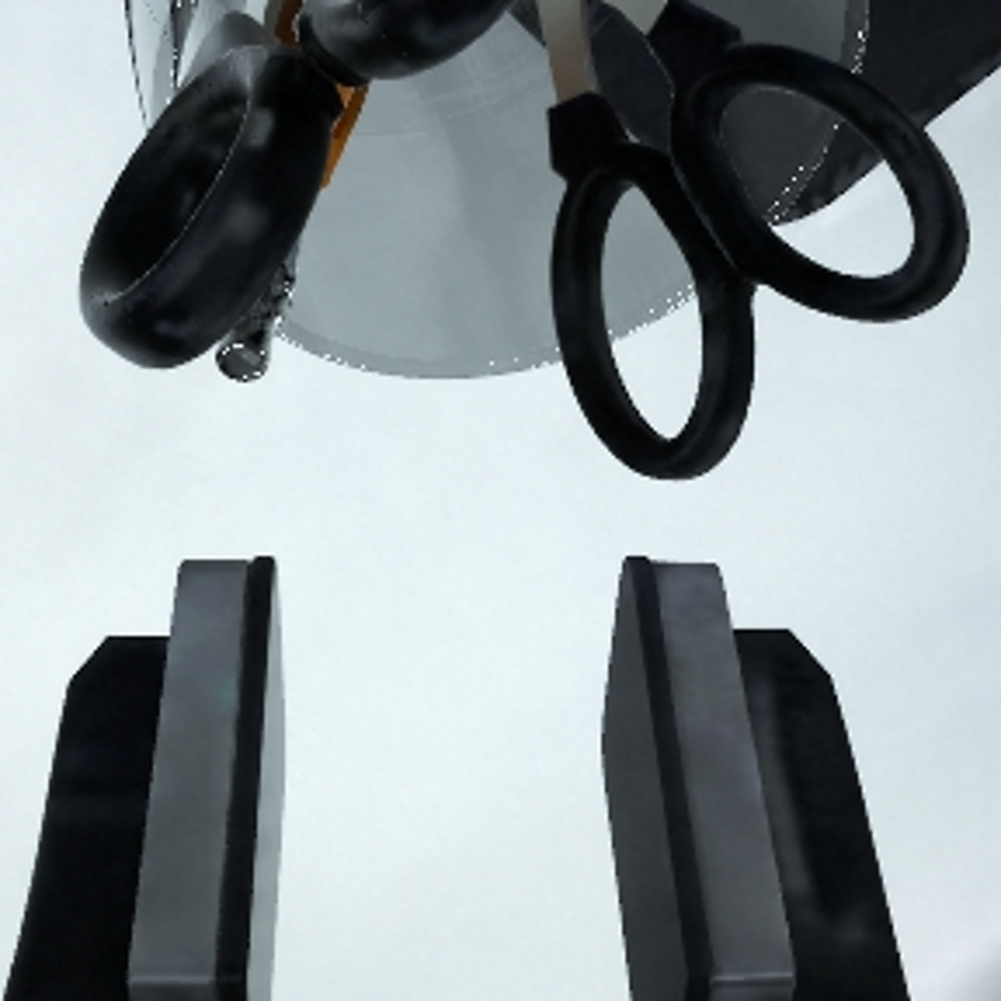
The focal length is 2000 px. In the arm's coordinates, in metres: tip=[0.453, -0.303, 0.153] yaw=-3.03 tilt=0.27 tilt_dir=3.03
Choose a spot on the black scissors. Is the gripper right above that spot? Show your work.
Black scissors: at (213, 137)
Spot straight below the gripper: (246, 113)
Error right in the picture ~ -0.002 m
Error up in the picture ~ -0.004 m
Picture right, in the arm's axes = (cos(yaw), sin(yaw)) = (cos(-3.03), sin(-3.03)) = (-0.994, -0.111)
Picture up, in the arm's axes = (-sin(yaw), cos(yaw)) = (0.111, -0.994)
Move = error right * picture right + error up * picture up = -0.002 * (-0.994, -0.111) + (-0.004) * (0.111, -0.994) = (0.002, 0.004) m
Target = tip + move = (0.453, -0.303) + (0.002, 0.004) = (0.455, -0.299) m
Length of the move = sqrt(0.002**2 + 0.004**2) = 0.004 m
Lined up (within 0.02 m)? 0.004 < 0.02, so yes
